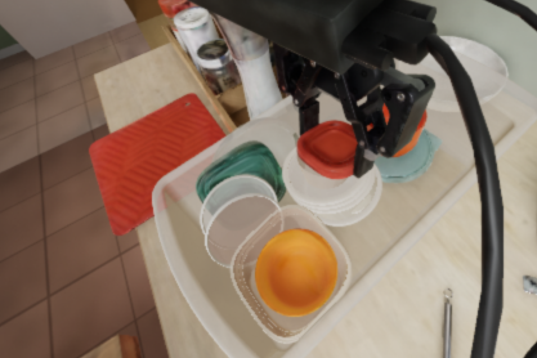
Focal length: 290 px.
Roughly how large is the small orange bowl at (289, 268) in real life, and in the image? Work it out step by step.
Physical size ≈ 7.9 cm
Opposite edges: (265, 303), (326, 242)
Size in pixels = √((326 - 265)² + (303 - 242)²) = 86 px
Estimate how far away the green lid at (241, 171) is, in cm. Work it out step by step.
Physical size ≈ 8.5 cm
Opposite edges: (202, 172), (282, 170)
Size in pixels = √((282 - 202)² + (172 - 170)²) = 80 px
Distance from the camera = focal length × physical size / size in pixels = 290 × 8.5 / 80 = 30.8 cm
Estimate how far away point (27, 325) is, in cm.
116.3
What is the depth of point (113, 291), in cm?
120.4
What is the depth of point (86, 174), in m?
1.590
